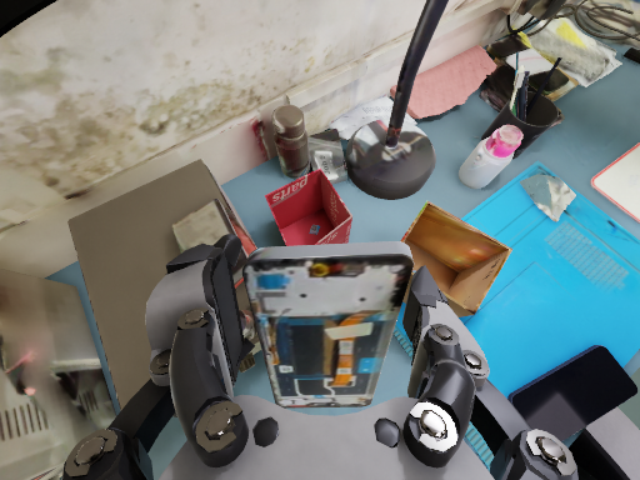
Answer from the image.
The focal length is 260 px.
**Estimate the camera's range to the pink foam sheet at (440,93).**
55.7 cm.

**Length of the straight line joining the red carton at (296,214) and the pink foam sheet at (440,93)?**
41.7 cm.

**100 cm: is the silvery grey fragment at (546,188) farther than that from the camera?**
No.

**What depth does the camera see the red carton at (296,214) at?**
45.2 cm.

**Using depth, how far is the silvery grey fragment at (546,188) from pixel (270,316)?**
59.1 cm.

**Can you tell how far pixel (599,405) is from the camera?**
35.5 cm.

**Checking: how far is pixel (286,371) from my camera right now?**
17.7 cm.

